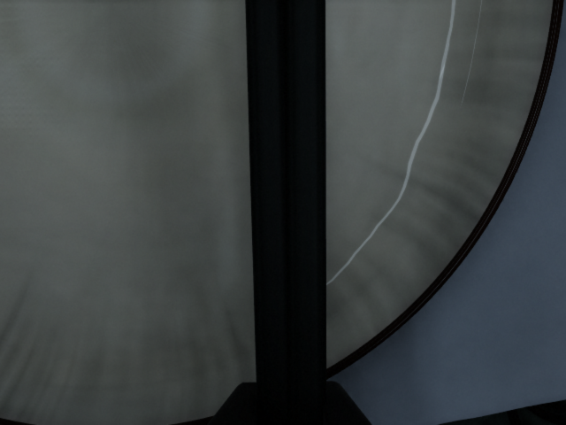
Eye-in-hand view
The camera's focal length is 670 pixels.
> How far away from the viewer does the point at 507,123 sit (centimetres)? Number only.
13
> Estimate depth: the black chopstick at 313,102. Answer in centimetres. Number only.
9
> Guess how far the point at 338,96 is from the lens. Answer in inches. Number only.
6
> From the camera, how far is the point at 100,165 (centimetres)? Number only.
16
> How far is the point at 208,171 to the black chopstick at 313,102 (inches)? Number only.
3
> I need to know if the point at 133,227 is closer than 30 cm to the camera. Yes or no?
Yes.
